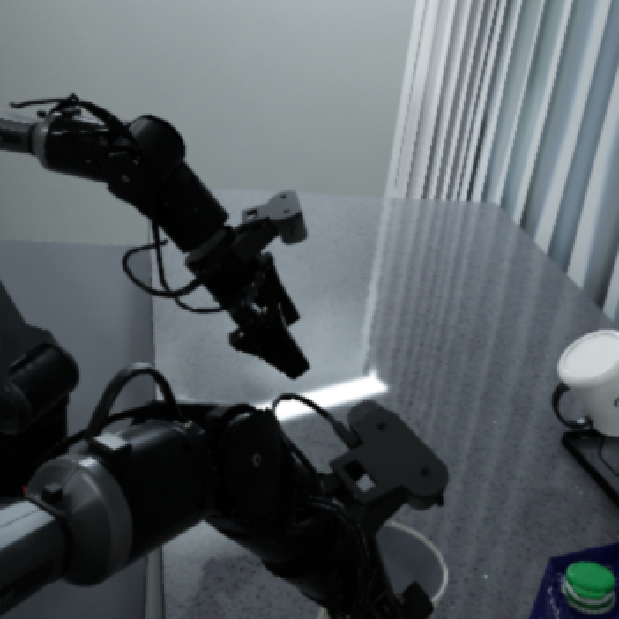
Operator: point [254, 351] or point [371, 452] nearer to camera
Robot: point [371, 452]
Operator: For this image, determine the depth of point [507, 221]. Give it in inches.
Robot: 68.2
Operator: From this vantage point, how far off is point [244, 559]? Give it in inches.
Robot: 32.7
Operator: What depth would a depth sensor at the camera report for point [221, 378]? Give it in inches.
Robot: 43.2
